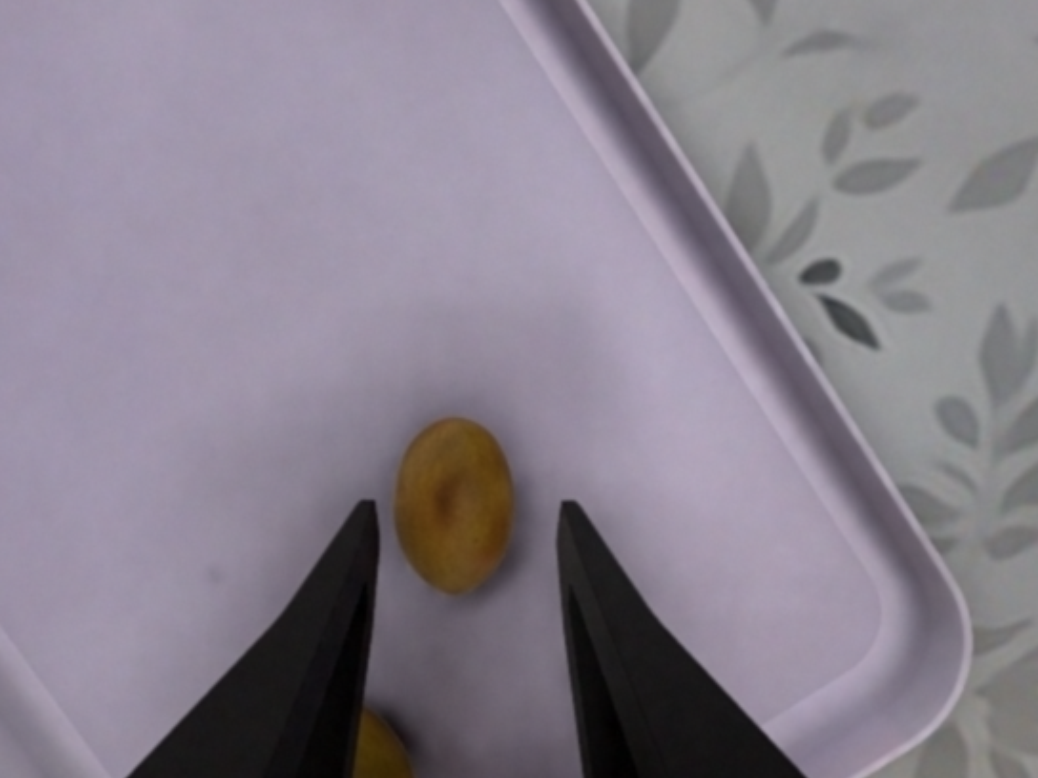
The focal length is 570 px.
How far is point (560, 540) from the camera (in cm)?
11.5
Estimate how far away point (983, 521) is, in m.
0.147
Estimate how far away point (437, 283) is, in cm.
14.0
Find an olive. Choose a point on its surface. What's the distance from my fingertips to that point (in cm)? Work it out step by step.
Where the fingertips would meet: at (468, 518), depth ≈ 11.8 cm
Olive: at (437, 504), depth ≈ 11.7 cm
Forward = object depth − fingertip depth = 11.7 − 11.8 = -0.1 cm
Right of the fingertips ≈ -0.6 cm
Down from the fingertips ≈ -0.3 cm
Distance = √(forward² + right² + down²) = √((-0.1)² + (-0.6)² + (-0.3)²) = 0.7 cm
